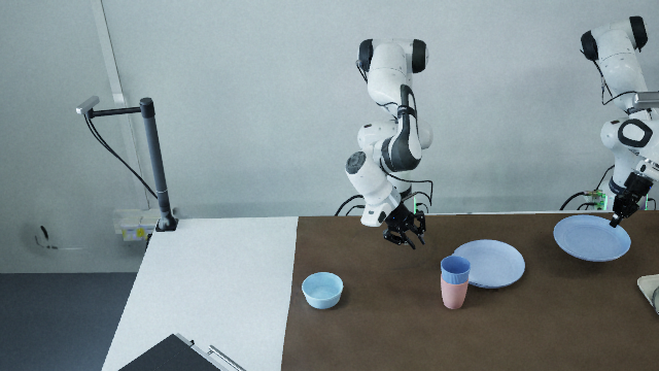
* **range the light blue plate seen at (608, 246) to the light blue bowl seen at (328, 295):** 0.85 metres
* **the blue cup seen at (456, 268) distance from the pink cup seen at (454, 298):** 0.09 metres
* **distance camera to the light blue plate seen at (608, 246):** 2.30 metres
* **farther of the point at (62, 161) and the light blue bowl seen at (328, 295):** the point at (62, 161)
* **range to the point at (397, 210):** 2.12 metres
